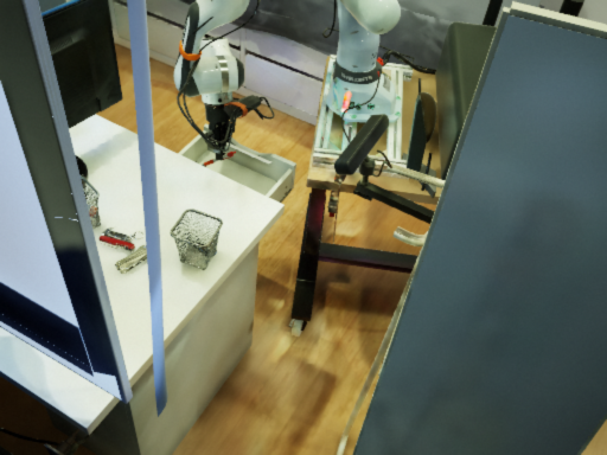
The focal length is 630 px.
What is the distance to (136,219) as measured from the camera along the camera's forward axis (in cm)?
160.9

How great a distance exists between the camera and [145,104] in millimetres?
621

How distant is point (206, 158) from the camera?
6.551 ft

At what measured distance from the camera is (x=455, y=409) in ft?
3.522

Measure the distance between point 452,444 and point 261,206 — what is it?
802mm

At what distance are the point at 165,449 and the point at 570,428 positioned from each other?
4.057ft

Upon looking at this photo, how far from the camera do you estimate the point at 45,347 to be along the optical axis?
1.025 metres

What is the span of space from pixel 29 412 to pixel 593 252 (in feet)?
5.901

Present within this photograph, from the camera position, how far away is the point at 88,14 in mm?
1508

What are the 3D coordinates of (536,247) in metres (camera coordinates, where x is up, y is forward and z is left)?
(-0.026, 0.853, -0.314)

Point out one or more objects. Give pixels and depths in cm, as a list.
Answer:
- wire mesh basket (190, 254): 147.8 cm
- red pocket knife (114, 244): 152.9 cm

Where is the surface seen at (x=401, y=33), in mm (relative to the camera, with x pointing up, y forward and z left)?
(783, 2554, -395)

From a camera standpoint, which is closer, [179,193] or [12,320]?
[12,320]

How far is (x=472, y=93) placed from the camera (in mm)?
1674

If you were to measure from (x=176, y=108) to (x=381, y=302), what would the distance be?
1.444 metres

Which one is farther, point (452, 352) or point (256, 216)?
point (256, 216)

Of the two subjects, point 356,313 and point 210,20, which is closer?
point 210,20

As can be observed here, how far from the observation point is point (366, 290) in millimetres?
2445
